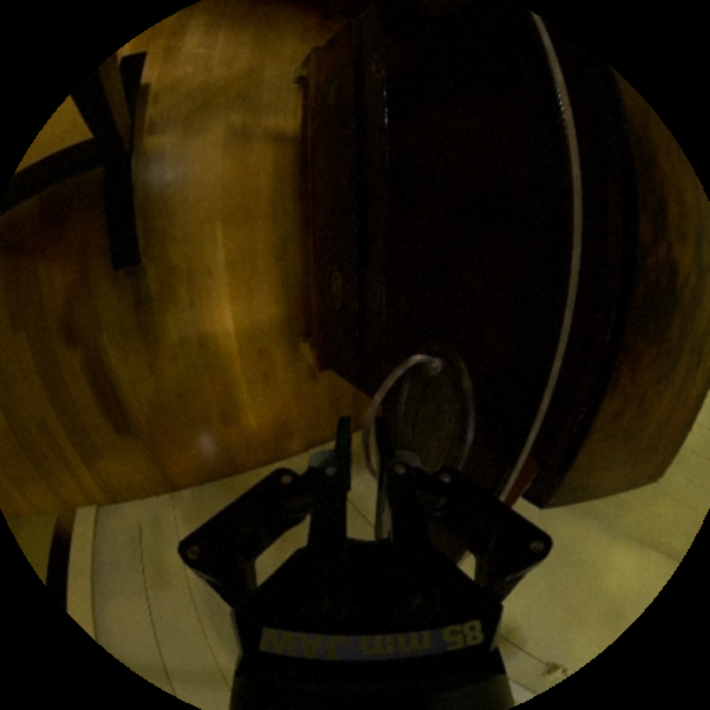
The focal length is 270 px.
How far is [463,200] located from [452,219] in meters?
0.010

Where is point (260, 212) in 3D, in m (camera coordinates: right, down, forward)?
(-0.279, -0.418, 0.672)

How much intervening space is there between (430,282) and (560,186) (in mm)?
74

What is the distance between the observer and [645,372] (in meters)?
0.178

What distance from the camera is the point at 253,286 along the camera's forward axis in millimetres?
741

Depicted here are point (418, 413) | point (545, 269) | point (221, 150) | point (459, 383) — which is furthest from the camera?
point (221, 150)

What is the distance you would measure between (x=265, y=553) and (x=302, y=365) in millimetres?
646

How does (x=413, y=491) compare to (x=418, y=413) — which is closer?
(x=413, y=491)

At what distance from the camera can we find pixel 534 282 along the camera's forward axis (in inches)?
3.08

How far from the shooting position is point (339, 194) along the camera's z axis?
51.2 centimetres

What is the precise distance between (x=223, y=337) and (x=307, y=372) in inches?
13.06

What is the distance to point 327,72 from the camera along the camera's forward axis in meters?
0.400

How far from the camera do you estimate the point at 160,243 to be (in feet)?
1.758

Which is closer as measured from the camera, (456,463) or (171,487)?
(456,463)

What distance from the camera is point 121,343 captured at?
0.545m

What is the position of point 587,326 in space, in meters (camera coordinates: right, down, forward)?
(0.418, -0.051, 0.349)

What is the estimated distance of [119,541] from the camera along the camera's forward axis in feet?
1.550
